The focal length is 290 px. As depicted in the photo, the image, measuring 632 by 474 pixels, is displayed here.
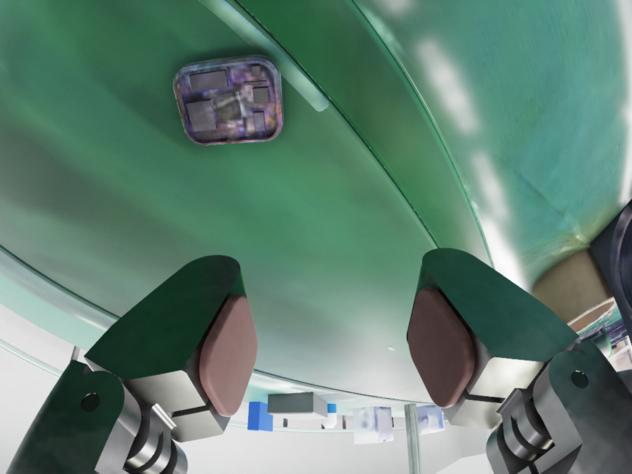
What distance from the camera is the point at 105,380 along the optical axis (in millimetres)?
44

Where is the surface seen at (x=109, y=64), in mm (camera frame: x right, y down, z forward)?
(-90, -75, 87)

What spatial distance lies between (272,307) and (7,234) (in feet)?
0.953

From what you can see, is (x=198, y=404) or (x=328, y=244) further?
(x=328, y=244)

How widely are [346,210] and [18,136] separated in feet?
0.699

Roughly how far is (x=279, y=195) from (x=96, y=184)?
115mm

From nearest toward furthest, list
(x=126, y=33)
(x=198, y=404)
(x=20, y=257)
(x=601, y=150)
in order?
(x=198, y=404), (x=126, y=33), (x=601, y=150), (x=20, y=257)

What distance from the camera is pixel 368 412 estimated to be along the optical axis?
84.5cm

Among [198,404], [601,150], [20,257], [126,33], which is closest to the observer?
[198,404]

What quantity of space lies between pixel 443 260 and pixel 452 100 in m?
0.070

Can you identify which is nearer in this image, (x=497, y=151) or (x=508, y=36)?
(x=508, y=36)

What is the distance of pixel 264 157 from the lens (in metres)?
0.132

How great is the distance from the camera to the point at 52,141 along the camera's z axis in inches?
4.34

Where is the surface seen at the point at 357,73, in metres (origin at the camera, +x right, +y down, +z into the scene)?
(0.016, -0.063, 0.098)

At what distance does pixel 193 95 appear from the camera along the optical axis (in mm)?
99

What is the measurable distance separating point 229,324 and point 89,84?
0.416ft

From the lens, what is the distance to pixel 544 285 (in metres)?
0.212

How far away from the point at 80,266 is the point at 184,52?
0.230m

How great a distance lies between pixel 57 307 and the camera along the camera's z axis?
0.287 metres

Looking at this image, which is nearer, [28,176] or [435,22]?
[435,22]

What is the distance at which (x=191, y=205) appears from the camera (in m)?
0.155

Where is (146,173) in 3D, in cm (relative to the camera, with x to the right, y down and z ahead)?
(-9.2, -3.4, 13.6)

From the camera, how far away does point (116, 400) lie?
0.041 metres
